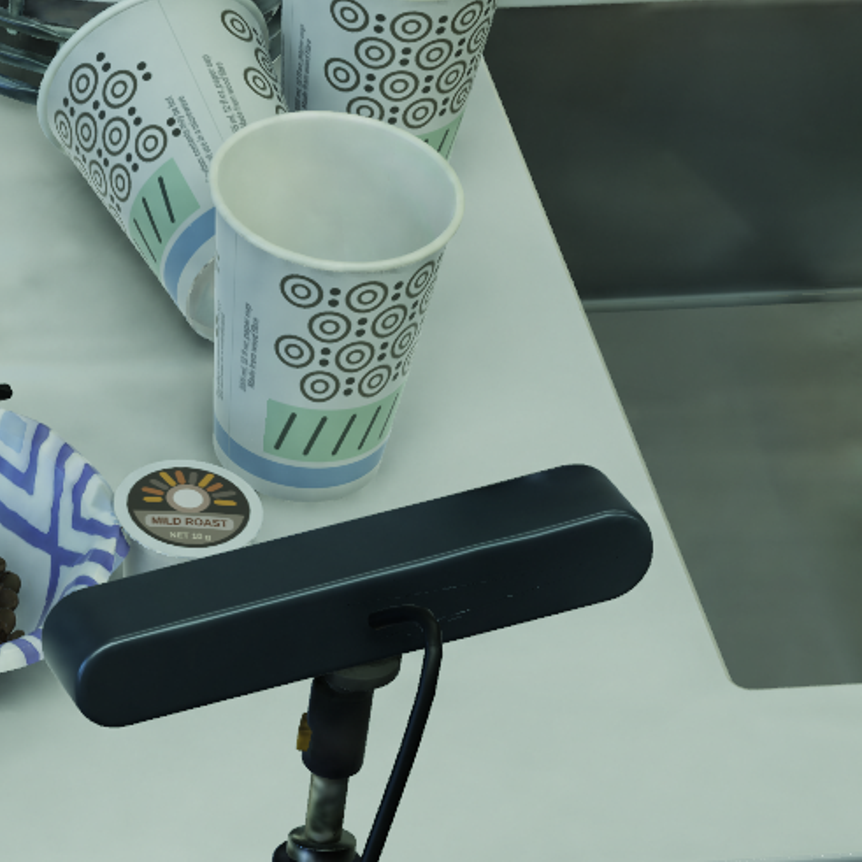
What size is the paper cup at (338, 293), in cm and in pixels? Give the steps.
True size: about 13.5 cm
Endpoints: (334, 112), (344, 496)
Size in the image = sqrt((344 - 334)^2 + (496 - 112)^2) = 384 px
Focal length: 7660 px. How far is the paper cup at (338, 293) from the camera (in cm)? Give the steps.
Distance = focal length * true size / size in the image = 7660 * 13.5 / 384 = 269.3 cm
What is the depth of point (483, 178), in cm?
283.6
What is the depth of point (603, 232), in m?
3.04
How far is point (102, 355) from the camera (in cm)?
273.4
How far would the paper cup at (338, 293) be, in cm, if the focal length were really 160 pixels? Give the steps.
Distance = focal length * true size / size in the image = 160 * 13.5 / 384 = 5.6 cm
